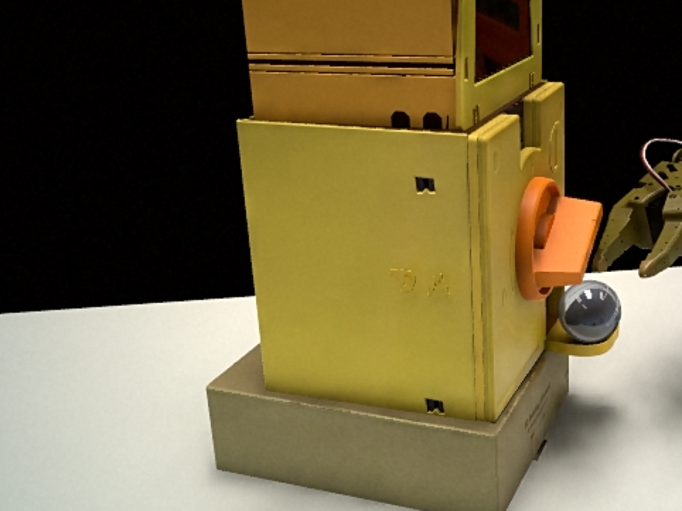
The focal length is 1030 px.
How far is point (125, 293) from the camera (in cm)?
209.9
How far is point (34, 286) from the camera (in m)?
2.075
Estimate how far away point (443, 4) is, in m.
0.631
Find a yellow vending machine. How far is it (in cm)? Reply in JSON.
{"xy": [449, 275], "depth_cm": 68.5}
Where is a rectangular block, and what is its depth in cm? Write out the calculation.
Pixel: (287, 445)
Edges: (211, 429), (544, 438)
Size in the image = sqrt((544 - 211)^2 + (438 - 429)^2) = 333 px
Actual size ≈ 25.6 cm
Depth = focal length * actual size / size in the image = 1030 * 25.6 / 333 = 79.2 cm
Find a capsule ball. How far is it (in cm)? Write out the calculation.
Pixel: (582, 312)
Edges: (557, 311), (621, 311)
Size in the image = 621 - 557 = 64 px
Actual size ≈ 5.0 cm
Depth = focal length * actual size / size in the image = 1030 * 5.0 / 64 = 80.5 cm
